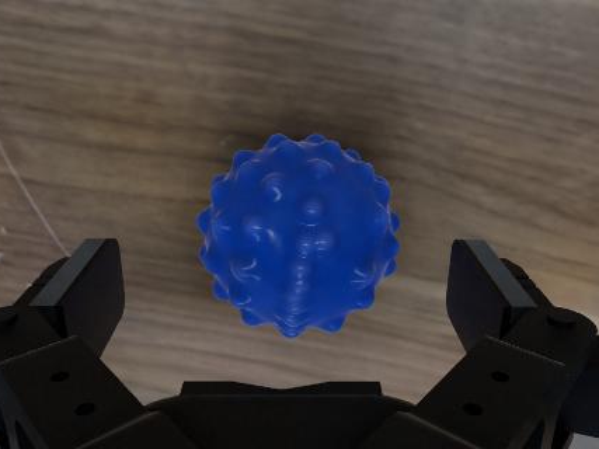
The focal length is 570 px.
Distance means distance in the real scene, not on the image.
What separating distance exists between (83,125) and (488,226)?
0.486 ft

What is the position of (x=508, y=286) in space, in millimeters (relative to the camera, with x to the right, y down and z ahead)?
(43, 13, 119)

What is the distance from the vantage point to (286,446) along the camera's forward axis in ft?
0.249

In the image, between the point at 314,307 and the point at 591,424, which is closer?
the point at 591,424

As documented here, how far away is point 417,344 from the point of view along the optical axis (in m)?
0.227

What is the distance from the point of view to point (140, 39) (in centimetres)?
18.7

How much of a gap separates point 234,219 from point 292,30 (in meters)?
0.070

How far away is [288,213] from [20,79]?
0.111 m

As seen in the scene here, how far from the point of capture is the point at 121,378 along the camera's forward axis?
23.6cm

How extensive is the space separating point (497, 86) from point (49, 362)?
0.162 m

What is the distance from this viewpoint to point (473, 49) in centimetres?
18.6

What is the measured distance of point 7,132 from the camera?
0.654 ft

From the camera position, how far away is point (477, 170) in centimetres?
20.1

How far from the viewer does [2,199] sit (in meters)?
0.208

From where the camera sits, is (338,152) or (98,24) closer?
(338,152)

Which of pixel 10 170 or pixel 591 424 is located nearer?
pixel 591 424

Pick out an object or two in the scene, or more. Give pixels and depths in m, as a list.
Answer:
- blue spiky ball [323, 230]: 0.148 m

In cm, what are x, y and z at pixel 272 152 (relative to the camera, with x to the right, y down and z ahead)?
(-0.8, -2.0, 16.2)
